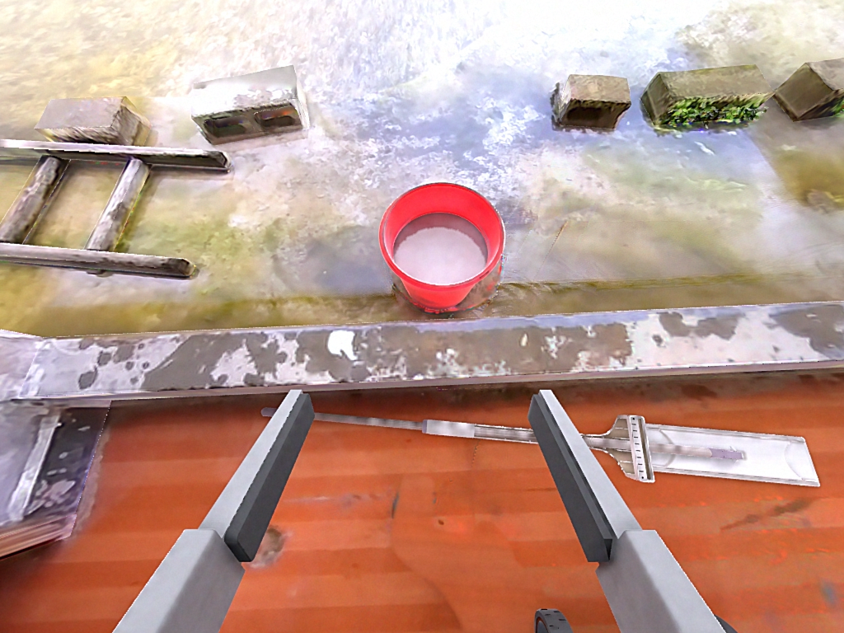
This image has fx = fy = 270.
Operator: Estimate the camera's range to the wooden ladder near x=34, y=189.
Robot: 0.997 metres
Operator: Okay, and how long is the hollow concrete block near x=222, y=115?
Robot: 0.426 metres
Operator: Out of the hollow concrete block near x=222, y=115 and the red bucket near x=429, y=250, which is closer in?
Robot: the red bucket
